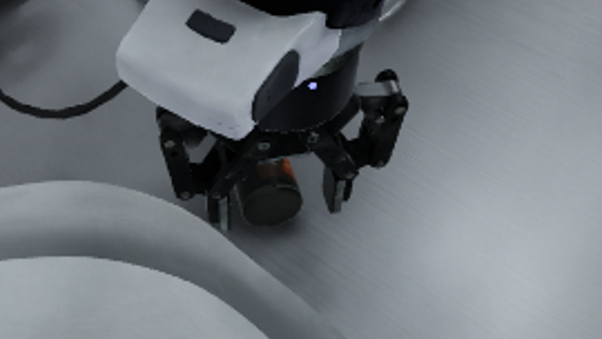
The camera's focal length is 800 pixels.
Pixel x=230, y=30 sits 12 inches from the camera.
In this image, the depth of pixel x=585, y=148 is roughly 23 inches.
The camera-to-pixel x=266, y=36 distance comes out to 12 inches.
